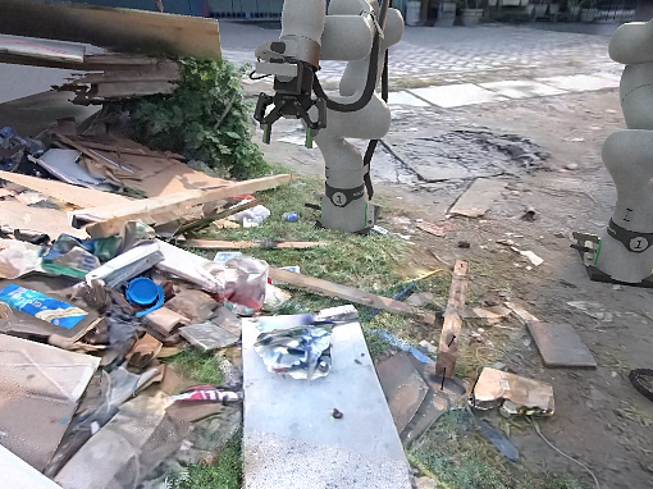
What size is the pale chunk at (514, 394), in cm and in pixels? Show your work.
Real span: about 14.2 cm
Opposite edges: (475, 386), (554, 402)
Apparent span = sqrt((554 - 475)^2 + (402 - 386)^2) = 81 px
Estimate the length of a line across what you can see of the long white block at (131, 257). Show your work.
Real span: about 16.7 cm
Opposite edges: (88, 284), (157, 242)
Apparent span = sqrt((157 - 88)^2 + (284 - 242)^2) = 81 px
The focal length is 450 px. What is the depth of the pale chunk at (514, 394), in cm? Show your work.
Distance from the camera = focal length * real span / apparent span = 450 * 14.2 / 81 = 78.9 cm
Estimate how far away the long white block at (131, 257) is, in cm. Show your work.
Distance from the camera = focal length * real span / apparent span = 450 * 16.7 / 81 = 92.8 cm
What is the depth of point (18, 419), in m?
0.63
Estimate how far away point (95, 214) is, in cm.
101.1
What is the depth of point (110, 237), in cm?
97.2
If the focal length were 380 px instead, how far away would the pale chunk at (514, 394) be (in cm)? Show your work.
Distance from the camera = focal length * real span / apparent span = 380 * 14.2 / 81 = 66.6 cm
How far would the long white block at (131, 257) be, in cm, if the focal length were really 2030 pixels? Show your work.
Distance from the camera = focal length * real span / apparent span = 2030 * 16.7 / 81 = 418.5 cm
